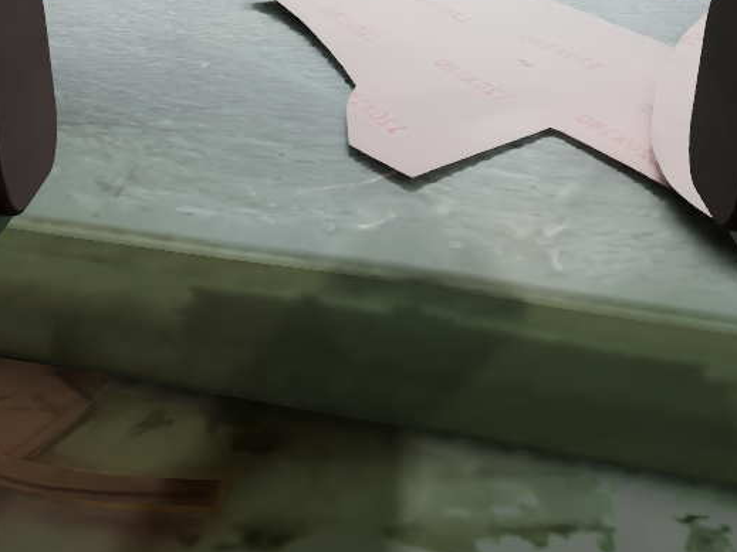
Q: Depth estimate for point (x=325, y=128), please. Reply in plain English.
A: Looks like 27.4 centimetres.
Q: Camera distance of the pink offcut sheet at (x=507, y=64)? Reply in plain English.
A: It's about 30.7 centimetres away.
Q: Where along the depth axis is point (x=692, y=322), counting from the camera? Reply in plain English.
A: Roughly 21.0 centimetres from the viewpoint.
